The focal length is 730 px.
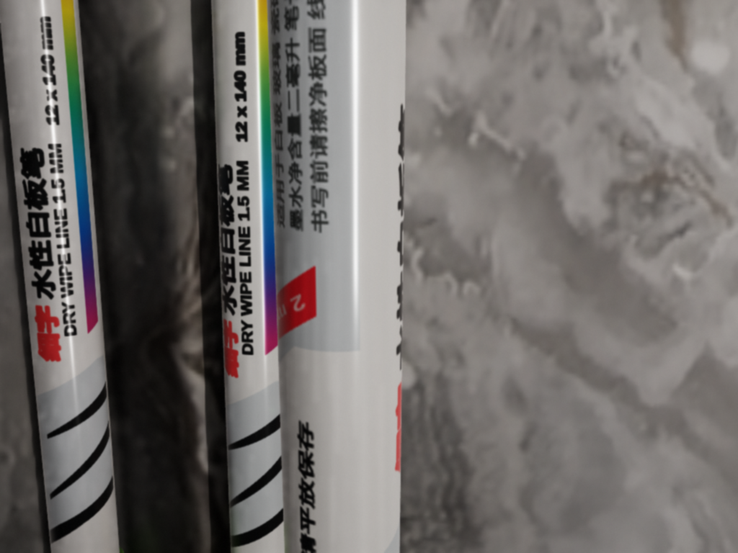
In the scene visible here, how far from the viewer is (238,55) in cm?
9.4

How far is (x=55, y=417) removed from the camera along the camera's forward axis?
0.348 feet

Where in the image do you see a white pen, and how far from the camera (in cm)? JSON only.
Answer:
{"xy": [354, 196], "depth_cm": 5.1}

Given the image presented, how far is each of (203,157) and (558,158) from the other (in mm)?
52

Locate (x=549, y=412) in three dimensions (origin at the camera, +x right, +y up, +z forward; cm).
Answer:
(2.8, -2.1, 11.4)

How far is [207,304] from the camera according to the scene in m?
0.11

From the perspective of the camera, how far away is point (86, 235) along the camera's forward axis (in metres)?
0.10

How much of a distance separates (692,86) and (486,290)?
41mm

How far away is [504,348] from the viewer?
4.40 inches

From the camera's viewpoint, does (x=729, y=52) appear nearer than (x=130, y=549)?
Yes

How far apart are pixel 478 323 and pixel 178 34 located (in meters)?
0.06

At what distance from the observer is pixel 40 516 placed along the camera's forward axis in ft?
0.40

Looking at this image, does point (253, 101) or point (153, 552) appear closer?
point (253, 101)

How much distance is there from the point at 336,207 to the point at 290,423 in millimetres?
18

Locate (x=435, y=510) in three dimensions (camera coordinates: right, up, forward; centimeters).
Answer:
(1.1, -3.8, 11.8)

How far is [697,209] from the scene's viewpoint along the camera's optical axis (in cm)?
10.6

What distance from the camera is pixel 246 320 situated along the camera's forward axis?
0.333 feet
